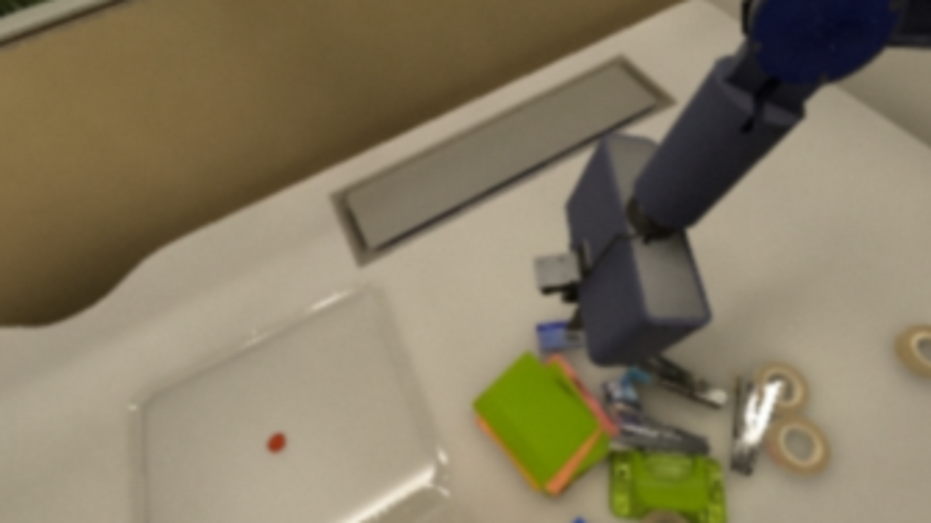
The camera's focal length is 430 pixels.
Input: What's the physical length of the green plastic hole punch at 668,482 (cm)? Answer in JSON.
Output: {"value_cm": 10}
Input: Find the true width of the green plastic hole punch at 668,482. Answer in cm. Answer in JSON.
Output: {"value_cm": 5}
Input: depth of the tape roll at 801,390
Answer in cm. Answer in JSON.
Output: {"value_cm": 41}
